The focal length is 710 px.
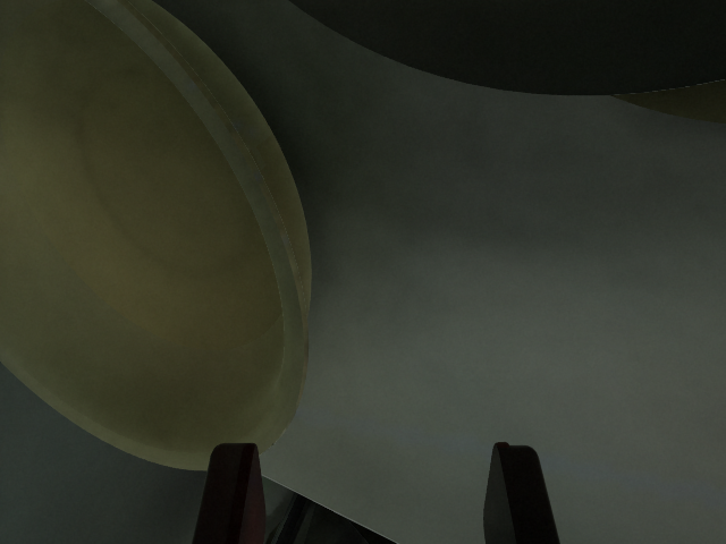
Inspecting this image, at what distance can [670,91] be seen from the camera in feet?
0.352

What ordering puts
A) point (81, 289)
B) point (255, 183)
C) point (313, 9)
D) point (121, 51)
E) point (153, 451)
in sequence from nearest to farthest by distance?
1. point (313, 9)
2. point (255, 183)
3. point (121, 51)
4. point (153, 451)
5. point (81, 289)

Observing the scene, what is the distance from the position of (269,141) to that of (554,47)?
101 mm

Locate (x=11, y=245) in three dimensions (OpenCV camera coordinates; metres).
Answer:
(-0.119, -0.009, 0.240)

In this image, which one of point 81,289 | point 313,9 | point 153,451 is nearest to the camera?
point 313,9

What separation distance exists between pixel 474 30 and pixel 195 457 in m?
0.170

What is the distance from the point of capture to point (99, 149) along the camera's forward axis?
0.732 ft

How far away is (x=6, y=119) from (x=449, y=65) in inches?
7.65

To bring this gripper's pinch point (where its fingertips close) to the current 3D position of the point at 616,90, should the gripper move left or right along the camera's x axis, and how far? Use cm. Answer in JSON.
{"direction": "right", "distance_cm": 2.1}

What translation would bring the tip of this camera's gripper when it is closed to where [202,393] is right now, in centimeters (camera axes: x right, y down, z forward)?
(-5.2, 0.3, 10.2)

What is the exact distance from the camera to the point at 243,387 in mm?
212

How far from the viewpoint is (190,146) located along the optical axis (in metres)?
0.203

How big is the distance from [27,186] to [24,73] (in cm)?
4.1

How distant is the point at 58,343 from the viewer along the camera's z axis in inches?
9.51

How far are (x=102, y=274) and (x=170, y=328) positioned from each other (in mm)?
31

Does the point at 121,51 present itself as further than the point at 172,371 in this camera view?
No

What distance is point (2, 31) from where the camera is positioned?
19.7 cm

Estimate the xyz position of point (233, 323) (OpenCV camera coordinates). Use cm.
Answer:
(-4.1, 1.6, 22.4)

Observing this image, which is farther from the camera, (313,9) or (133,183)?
(133,183)

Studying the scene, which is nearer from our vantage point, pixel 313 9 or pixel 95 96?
pixel 313 9

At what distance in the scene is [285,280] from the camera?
0.488ft

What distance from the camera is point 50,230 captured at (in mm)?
242

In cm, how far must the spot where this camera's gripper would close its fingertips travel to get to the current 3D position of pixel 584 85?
7.9

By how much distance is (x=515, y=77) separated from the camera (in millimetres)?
69

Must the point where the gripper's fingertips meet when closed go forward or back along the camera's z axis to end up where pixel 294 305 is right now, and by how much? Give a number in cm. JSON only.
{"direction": "forward", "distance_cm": 3.0}

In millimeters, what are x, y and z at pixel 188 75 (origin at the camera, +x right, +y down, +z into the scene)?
(-33, -37, 133)

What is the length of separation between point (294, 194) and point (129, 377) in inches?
4.33
